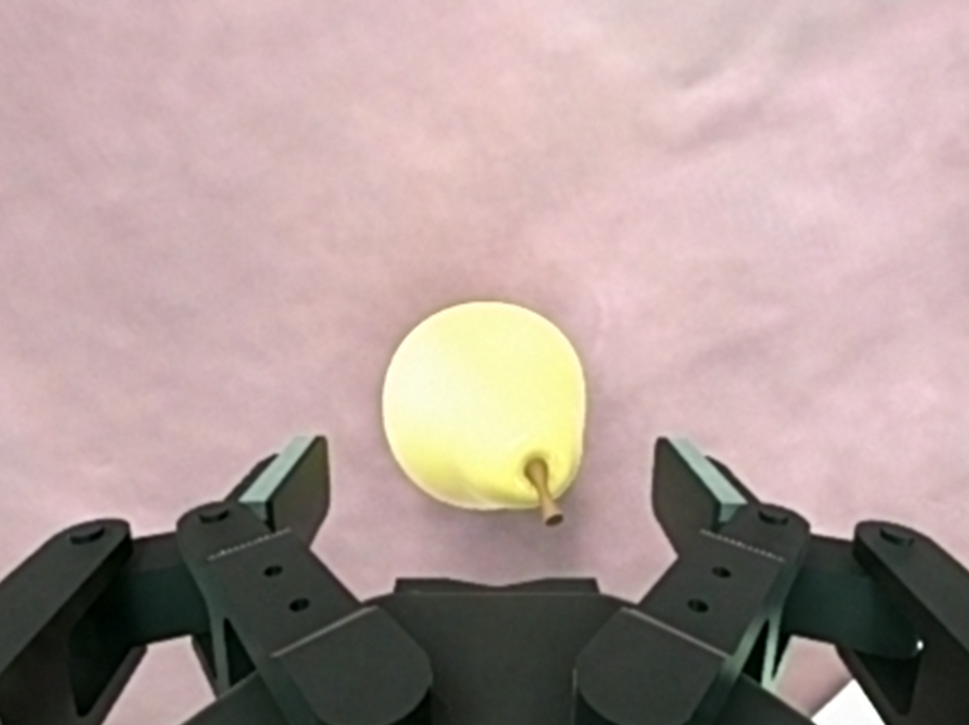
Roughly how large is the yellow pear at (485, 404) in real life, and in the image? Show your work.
True span ≈ 6.7 cm
Edges: (464, 507), (507, 306)
Span in the image = √((507 − 464)² + (507 − 306)²) = 206 px
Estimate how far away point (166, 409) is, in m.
0.24
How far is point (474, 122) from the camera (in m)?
0.21
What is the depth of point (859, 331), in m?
0.24
